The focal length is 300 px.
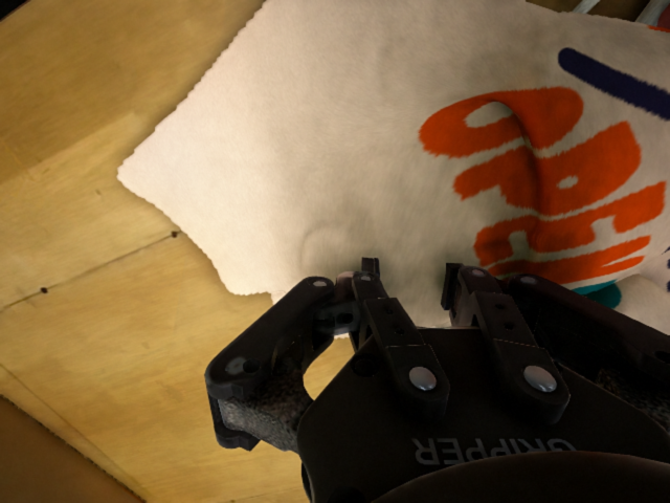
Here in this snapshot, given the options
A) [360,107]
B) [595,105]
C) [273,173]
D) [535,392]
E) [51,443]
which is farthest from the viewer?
[51,443]

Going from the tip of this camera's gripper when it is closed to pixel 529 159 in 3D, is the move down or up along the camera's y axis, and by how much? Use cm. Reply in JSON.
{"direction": "up", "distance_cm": 4.1}

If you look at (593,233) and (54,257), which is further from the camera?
(54,257)

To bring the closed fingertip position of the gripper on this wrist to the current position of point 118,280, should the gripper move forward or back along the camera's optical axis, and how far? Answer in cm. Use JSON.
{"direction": "forward", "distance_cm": 6.4}

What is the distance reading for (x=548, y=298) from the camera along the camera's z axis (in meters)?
0.106

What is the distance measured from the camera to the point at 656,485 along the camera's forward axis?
0.034 m

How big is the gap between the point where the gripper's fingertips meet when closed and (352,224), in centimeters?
3.9

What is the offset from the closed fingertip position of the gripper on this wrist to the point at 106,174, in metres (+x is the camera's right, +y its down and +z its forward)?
(-0.187, -0.055, 0.030)

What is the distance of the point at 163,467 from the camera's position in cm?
32.9

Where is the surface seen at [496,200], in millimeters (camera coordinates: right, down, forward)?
(67, -21, 125)

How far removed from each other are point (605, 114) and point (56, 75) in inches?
10.61

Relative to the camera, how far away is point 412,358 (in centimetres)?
7.6

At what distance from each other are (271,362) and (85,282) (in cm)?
23.1

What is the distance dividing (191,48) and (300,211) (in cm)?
11.1

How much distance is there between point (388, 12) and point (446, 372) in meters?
0.147

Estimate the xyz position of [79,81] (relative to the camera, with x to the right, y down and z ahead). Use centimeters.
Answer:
(-15.0, -10.0, 17.7)

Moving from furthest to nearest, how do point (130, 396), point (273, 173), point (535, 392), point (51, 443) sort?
point (51, 443) > point (130, 396) > point (273, 173) > point (535, 392)

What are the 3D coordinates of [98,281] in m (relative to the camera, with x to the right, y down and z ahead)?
(-0.183, 0.023, 0.233)

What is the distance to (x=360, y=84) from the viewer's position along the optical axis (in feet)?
0.448

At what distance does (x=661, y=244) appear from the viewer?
0.116m

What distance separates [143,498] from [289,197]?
42.6 centimetres

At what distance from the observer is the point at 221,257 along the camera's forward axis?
0.206m

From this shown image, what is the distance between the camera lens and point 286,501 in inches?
13.54

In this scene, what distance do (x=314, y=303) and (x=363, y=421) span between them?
0.157 ft

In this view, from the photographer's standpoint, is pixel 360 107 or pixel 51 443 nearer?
pixel 360 107

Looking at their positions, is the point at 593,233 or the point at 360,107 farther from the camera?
the point at 360,107

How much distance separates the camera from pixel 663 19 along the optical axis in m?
0.137
